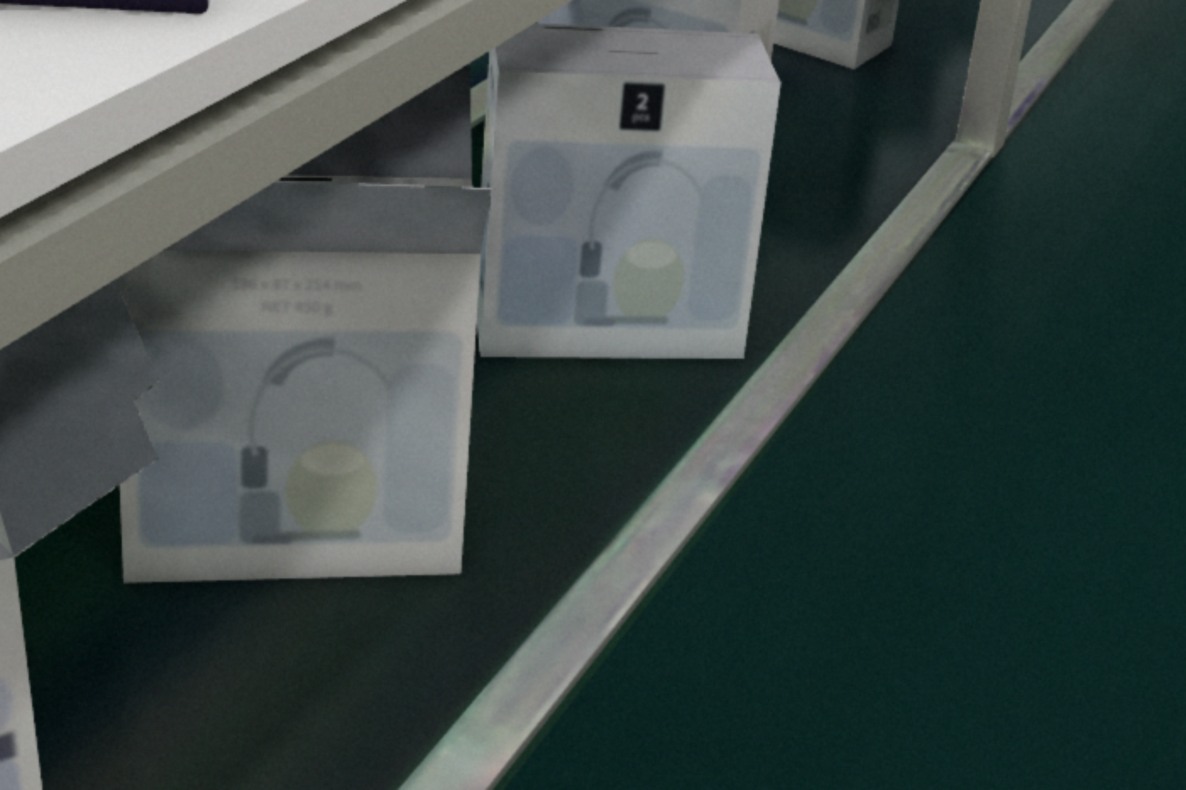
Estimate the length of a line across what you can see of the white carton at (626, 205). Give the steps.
Real size ≈ 23.2 cm
Opposite edges: (619, 358), (635, 28)
Size in the image = √((635 - 619)² + (358 - 28)²) = 330 px
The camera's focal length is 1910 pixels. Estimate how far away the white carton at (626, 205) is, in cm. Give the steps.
Depth = focal length × real size / size in the image = 1910 × 23.2 / 330 = 134.3 cm
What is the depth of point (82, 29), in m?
0.61
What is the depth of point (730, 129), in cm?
128.5
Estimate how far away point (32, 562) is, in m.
1.08
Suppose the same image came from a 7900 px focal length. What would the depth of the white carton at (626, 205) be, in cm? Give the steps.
Depth = focal length × real size / size in the image = 7900 × 23.2 / 330 = 555.4 cm
